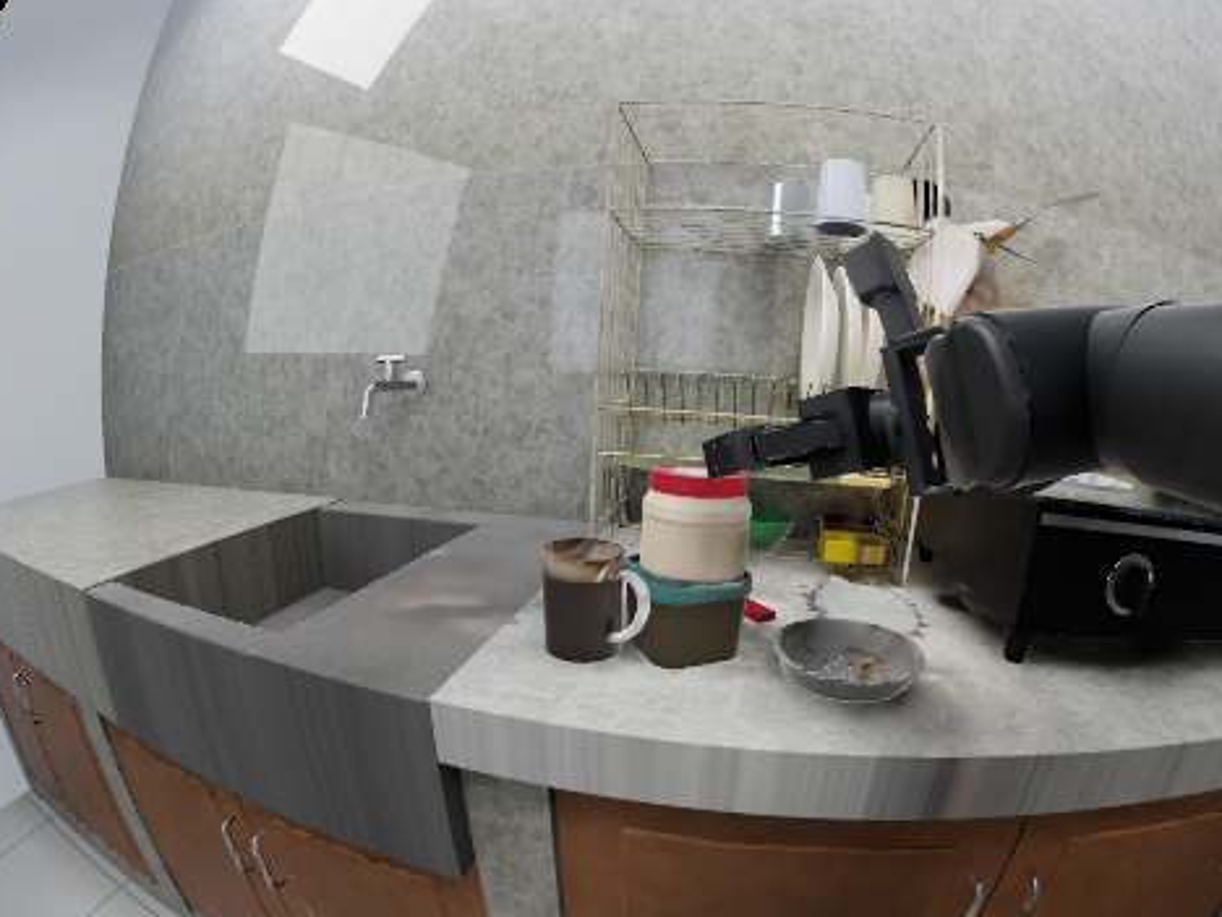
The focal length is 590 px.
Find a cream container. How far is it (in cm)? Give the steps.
Location: (669, 526)
Edge pixels: (642, 535), (749, 541)
Apparent size = √((749 − 642)² + (541 − 535)²) = 107 px
Actual size ≈ 8.6 cm
Depth = focal length × actual size ÷ apparent size = 590 × 8.6 ÷ 107 = 47.4 cm
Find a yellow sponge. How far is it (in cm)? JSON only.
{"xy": [855, 552], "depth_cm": 75.8}
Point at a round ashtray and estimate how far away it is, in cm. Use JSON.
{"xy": [823, 641], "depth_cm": 51.9}
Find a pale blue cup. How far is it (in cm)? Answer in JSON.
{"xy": [839, 194], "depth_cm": 62.0}
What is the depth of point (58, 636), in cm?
48.6
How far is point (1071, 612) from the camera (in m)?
0.459
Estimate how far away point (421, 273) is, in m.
0.913
